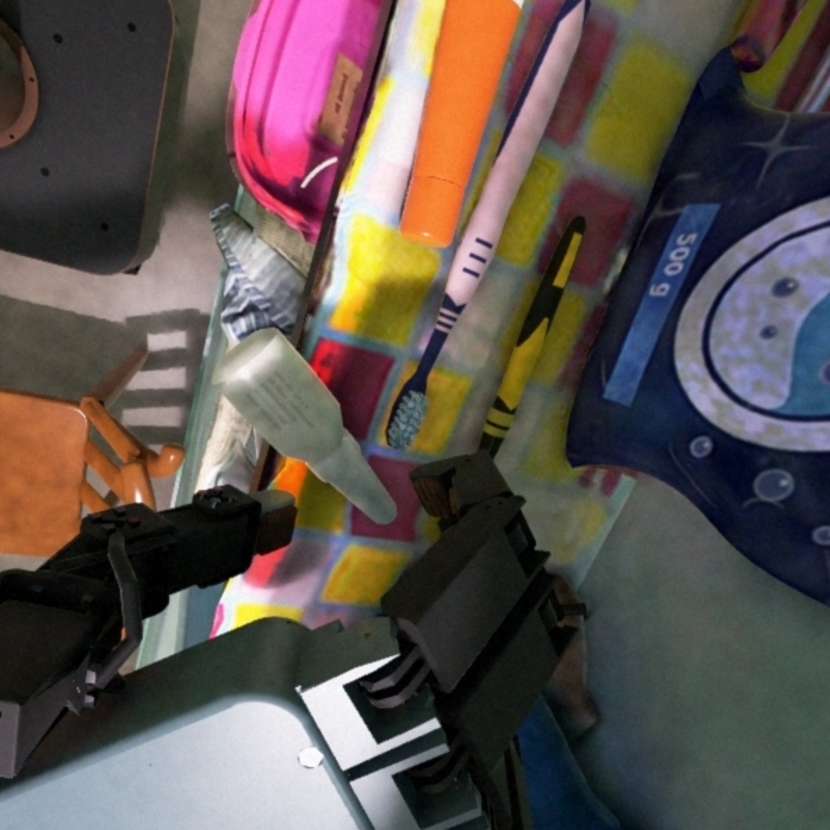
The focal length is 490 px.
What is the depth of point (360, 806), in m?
0.107
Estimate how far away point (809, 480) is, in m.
0.173
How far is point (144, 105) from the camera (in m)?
0.791
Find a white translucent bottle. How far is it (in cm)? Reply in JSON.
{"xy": [294, 427], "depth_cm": 19.2}
